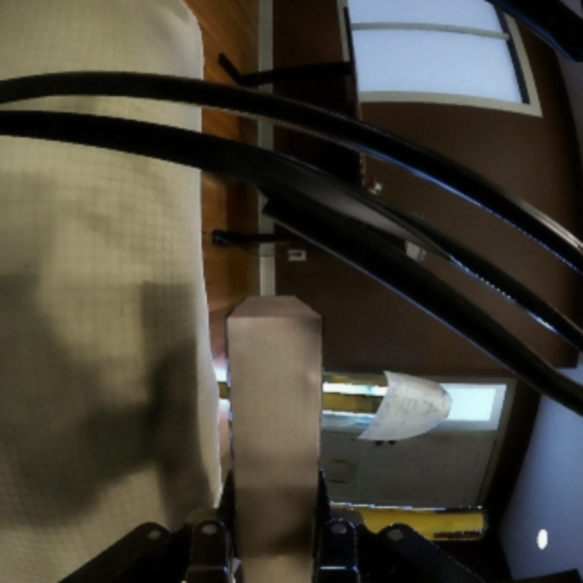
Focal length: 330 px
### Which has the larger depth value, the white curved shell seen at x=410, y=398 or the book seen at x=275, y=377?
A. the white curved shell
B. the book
A.

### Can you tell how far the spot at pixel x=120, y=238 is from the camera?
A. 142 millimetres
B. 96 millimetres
A.

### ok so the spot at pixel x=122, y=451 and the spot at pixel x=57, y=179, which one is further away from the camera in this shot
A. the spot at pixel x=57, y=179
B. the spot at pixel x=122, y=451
B.

